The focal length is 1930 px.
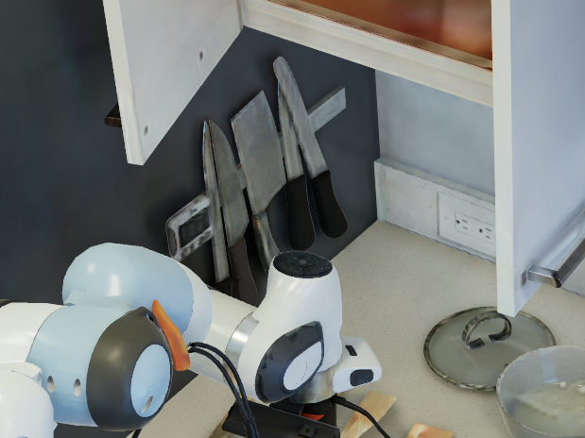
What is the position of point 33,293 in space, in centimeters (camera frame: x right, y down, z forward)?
(-30.8, 8.8, 228.7)

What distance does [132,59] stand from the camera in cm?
208.4

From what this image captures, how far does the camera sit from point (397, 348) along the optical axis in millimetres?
2643

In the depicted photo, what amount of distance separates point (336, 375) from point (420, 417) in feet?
1.03

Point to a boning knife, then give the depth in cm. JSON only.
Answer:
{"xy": [296, 202], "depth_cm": 266.1}

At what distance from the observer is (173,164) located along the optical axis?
2.43 meters

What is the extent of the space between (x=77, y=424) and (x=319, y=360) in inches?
17.47

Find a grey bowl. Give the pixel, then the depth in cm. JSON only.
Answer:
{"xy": [545, 389], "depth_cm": 253.7}

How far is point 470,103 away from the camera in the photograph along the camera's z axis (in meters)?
2.68

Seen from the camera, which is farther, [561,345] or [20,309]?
[561,345]

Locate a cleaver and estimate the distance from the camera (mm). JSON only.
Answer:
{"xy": [258, 151], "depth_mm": 2559}

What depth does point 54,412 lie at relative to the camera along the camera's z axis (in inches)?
70.26

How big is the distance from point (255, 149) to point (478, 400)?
1.452 feet

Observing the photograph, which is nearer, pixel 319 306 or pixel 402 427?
pixel 319 306

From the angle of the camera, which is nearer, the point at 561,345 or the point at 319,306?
the point at 319,306

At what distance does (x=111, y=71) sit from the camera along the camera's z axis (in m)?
2.27

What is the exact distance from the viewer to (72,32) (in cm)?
219.6

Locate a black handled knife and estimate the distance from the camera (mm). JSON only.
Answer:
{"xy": [334, 218], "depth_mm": 2756}

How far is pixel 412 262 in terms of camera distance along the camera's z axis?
9.173 ft

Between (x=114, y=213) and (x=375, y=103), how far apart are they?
1.842ft

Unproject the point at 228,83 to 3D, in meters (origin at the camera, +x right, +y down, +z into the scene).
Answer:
(-0.083, -0.174, 2.475)
